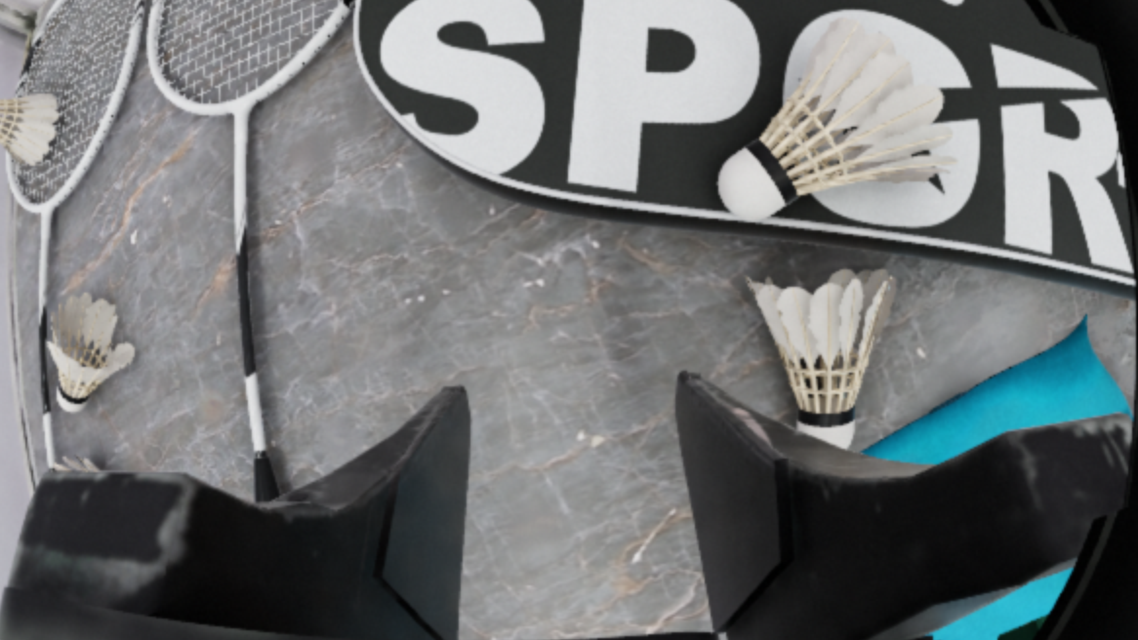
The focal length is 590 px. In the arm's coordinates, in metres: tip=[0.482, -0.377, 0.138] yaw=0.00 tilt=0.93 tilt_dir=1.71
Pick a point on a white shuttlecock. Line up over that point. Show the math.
White shuttlecock: at (842, 320)
Spot straight below the gripper: (613, 361)
Offset right in the image ≈ 0.093 m
Offset up in the image ≈ 0.013 m
Image right, in the arm's axes = (cos(yaw), sin(yaw)) = (cos(0.00), sin(0.00)) = (1.000, 0.000)
Image up, in the arm's axes = (-sin(yaw), cos(yaw)) = (0.000, 1.000)
Move = offset right · image right + offset up · image up = 0.093 · (1.000, 0.000) + 0.013 · (0.000, 1.000) = (0.093, 0.013) m
Target = tip + move = (0.482, -0.377) + (0.093, 0.013) = (0.575, -0.364) m
Distance to move = √(0.093² + 0.013²) = 0.094 m
Lined up before the move (within 0.02 m)? 0.094 ≥ 0.02, so no
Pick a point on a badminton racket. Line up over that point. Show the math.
Badminton racket: at (262, 486)
Spot straight below the gripper: (613, 361)
Offset right in the image ≈ -0.189 m
Offset up in the image ≈ -0.059 m
Image right, in the arm's axes = (cos(yaw), sin(yaw)) = (cos(0.00), sin(0.00)) = (1.000, 0.000)
Image up, in the arm's axes = (-sin(yaw), cos(yaw)) = (0.000, 1.000)
Move = offset right · image right + offset up · image up = -0.189 · (1.000, 0.000) + (-0.059) · (0.000, 1.000) = (-0.189, -0.059) m
Target = tip + move = (0.482, -0.377) + (-0.189, -0.059) = (0.293, -0.436) m
Distance to move = √((-0.189)² + (-0.059)²) = 0.198 m
Lined up before the move (within 0.02 m)? 0.198 ≥ 0.02, so no
